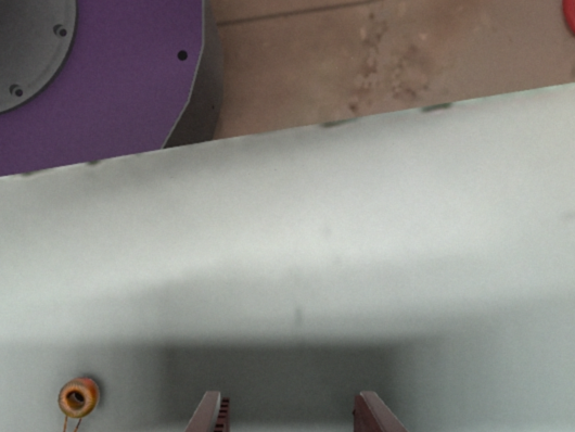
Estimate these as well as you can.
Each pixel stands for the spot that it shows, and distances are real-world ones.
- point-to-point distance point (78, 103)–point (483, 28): 28.1 inches.
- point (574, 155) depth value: 7.3 inches.
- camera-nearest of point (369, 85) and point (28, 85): Point (28, 85).
